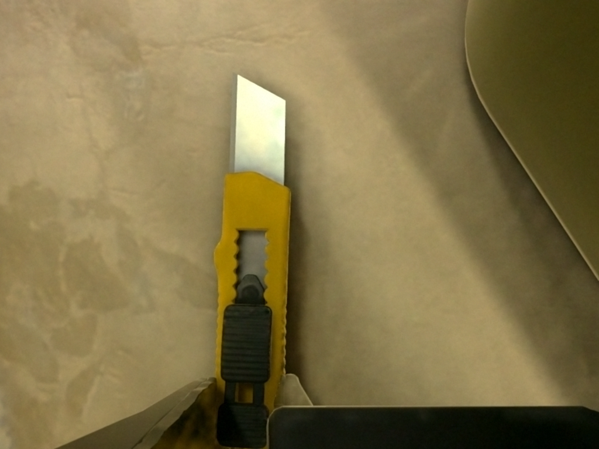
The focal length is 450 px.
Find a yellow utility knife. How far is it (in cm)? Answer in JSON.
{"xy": [259, 111], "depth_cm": 14.4}
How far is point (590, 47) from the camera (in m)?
0.09
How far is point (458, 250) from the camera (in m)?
0.16
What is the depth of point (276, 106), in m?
0.14
